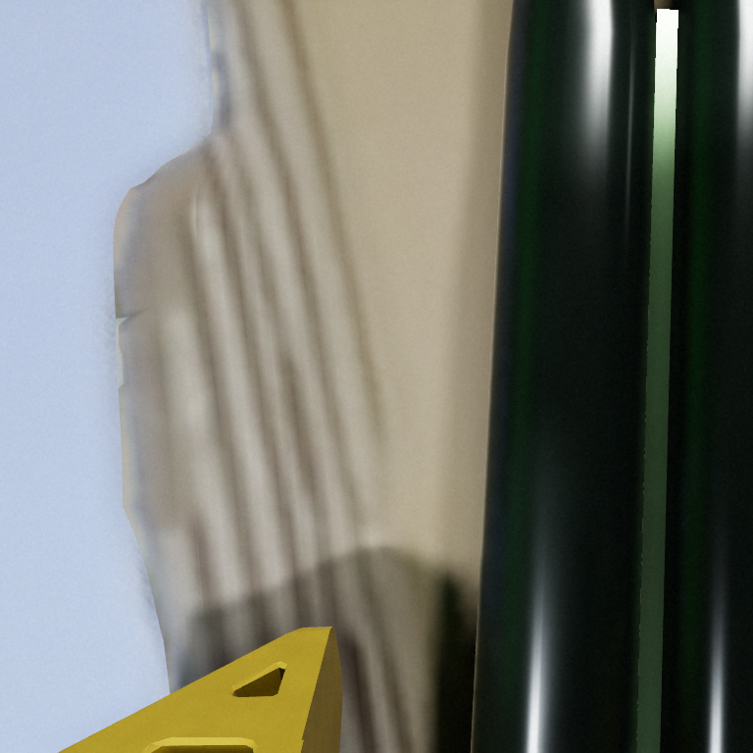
Looking down the gripper's axis, the fingertips are behind the spot at pixel (460, 653) by 9 mm.
The horizontal offset in the image from the tool tip to the spot at pixel (460, 653) is 13 mm left.
The TCP must translate sideways to align with the spot at pixel (255, 0), by 45 mm left.
The gripper's remaining advance to be level with the spot at pixel (255, 0) is 79 mm.
